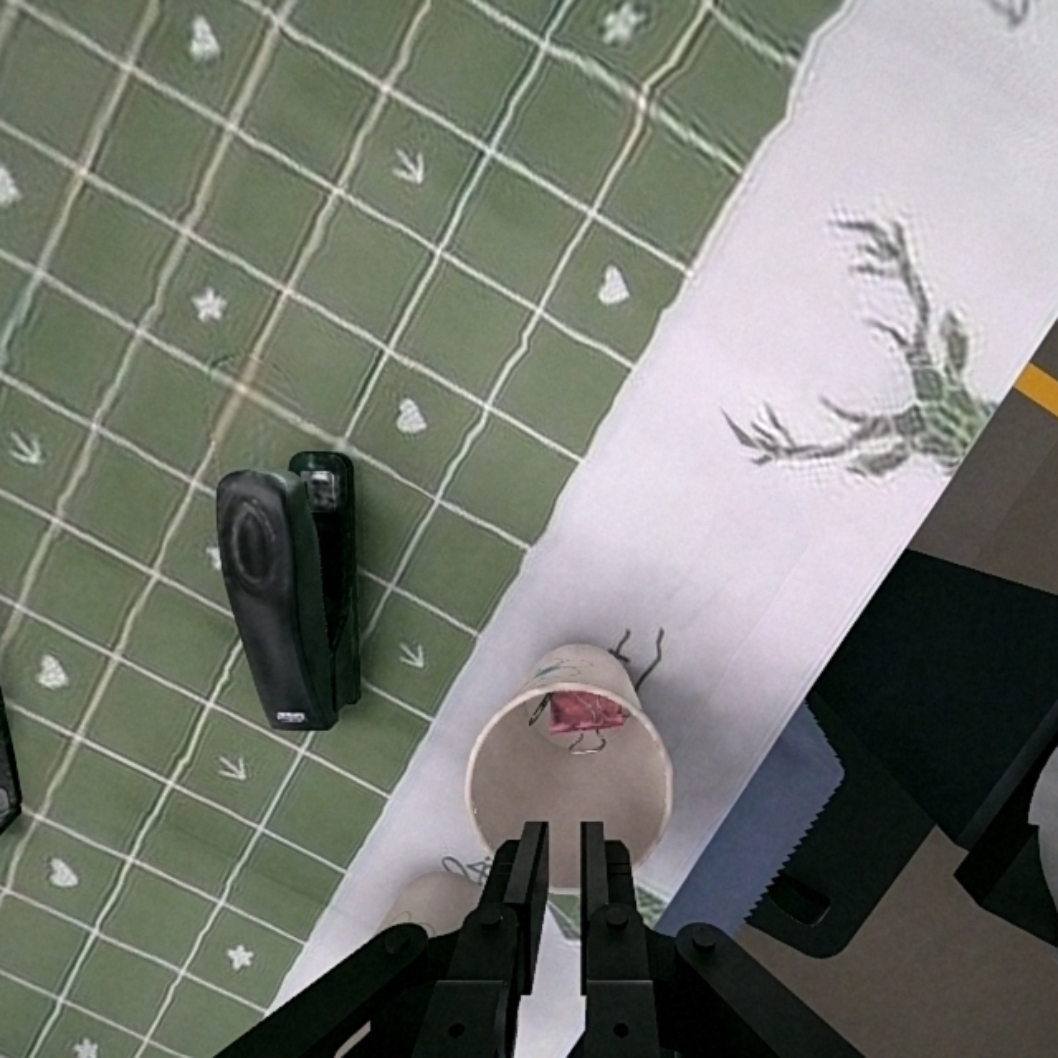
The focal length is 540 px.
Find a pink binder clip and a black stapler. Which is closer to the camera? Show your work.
Pink binder clip: pixel (592, 711), depth ≈ 24.7 cm
Black stapler: pixel (293, 513), depth ≈ 20.3 cm
Compare the depths: 20.3 < 24.7
Closer: black stapler
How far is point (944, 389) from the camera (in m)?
0.25
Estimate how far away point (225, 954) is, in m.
0.29
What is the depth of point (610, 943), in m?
0.11
